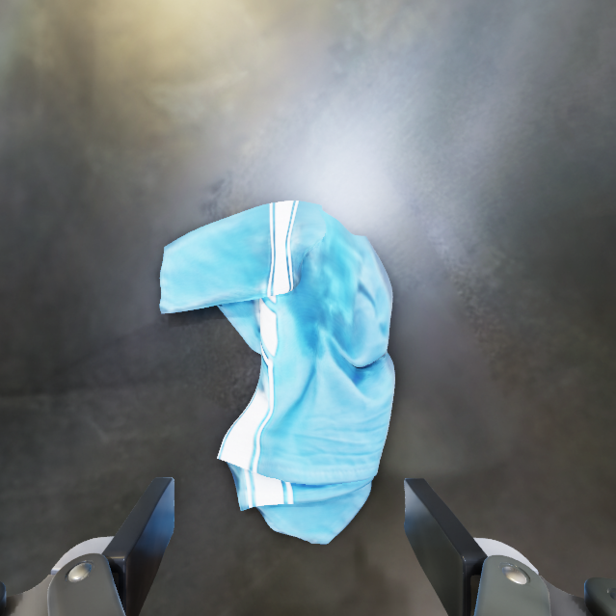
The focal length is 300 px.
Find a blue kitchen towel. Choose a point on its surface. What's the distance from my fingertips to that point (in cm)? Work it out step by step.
Where the fingertips would meet: at (290, 482), depth ≈ 12.6 cm
Blue kitchen towel: at (316, 461), depth ≈ 25.1 cm
Forward = object depth - fingertip depth = 25.1 - 12.6 = 12.5 cm
Right of the fingertips ≈ 2.7 cm
Down from the fingertips ≈ 5.9 cm
Distance = sqrt(forward^2 + right^2 + down^2) = sqrt(12.5^2 + 2.7^2 + 5.9^2) = 14.1 cm
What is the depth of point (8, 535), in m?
0.31
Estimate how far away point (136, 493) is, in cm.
29.9
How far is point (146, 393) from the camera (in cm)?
30.8
